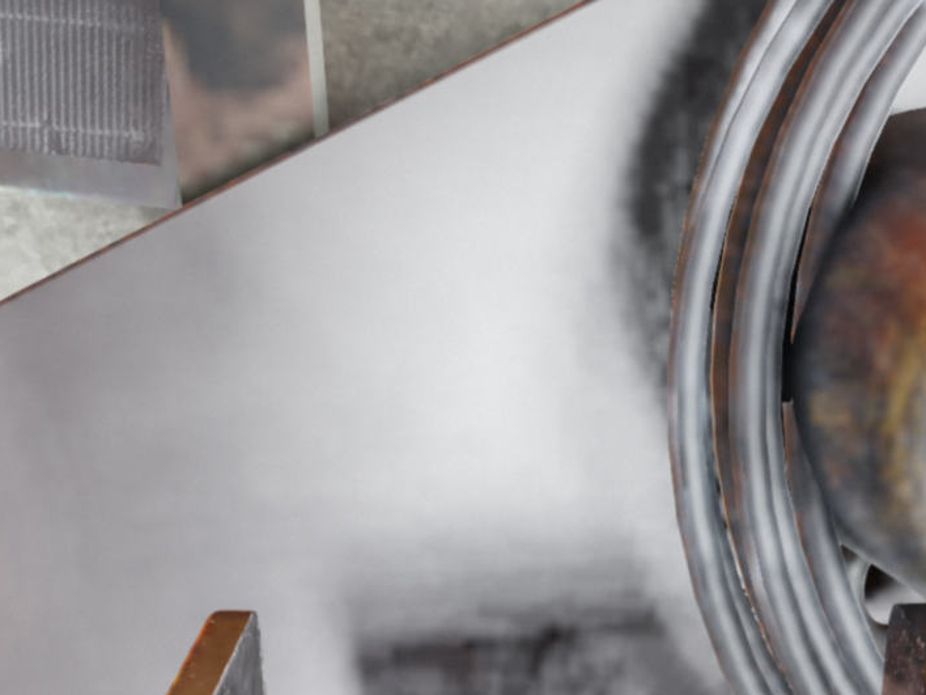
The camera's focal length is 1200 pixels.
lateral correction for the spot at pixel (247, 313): left: 5.6 cm
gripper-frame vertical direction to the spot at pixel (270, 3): up
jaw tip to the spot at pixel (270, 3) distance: 12.3 cm
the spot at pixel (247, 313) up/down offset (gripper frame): up: 3.8 cm
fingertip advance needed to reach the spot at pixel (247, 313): 4.6 cm
